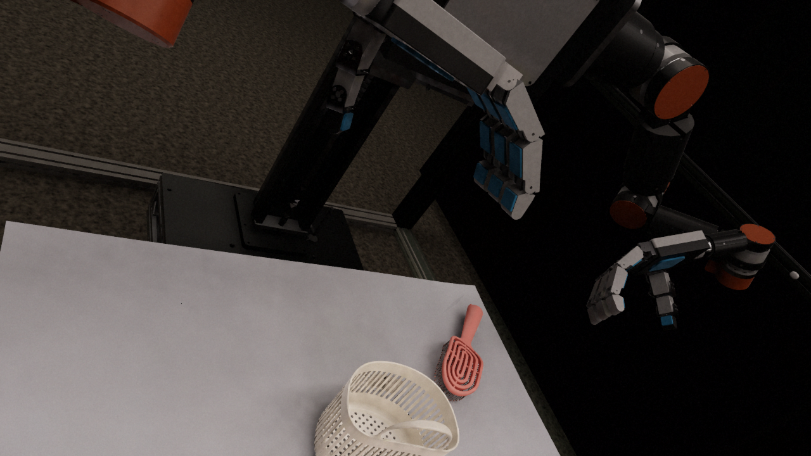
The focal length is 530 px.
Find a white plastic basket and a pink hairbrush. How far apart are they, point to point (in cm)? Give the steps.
White plastic basket: at (404, 425), depth ≈ 58.1 cm
Pink hairbrush: at (453, 377), depth ≈ 84.9 cm
Gap in the image plane ≈ 8.1 cm
Depth gap = 84.9 - 58.1 = 26.8 cm
Distance = √(gap in the image plane² + depth gap²) = √(8.1² + 26.8²) = 28.0 cm
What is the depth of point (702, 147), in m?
1.716
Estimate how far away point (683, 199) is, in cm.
173.3
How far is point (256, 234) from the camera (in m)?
1.307
